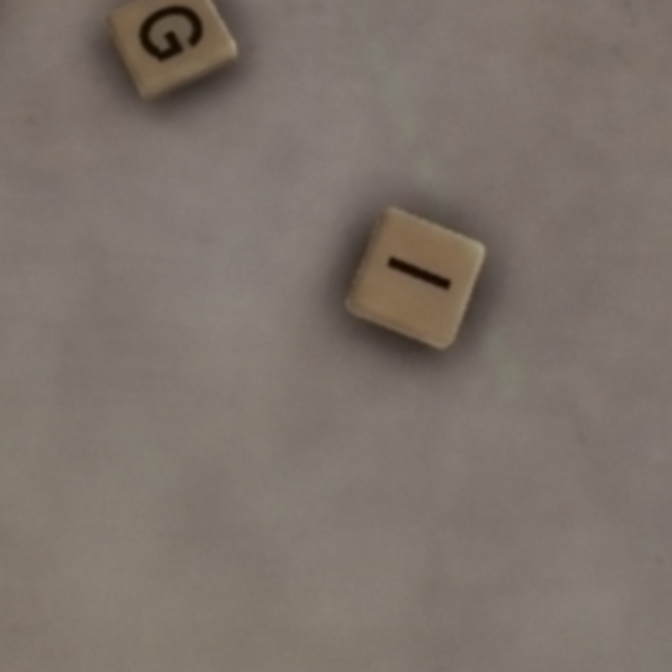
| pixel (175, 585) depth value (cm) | 13.1 |
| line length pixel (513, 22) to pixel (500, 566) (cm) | 10.4 |
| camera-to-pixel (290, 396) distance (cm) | 13.7 |
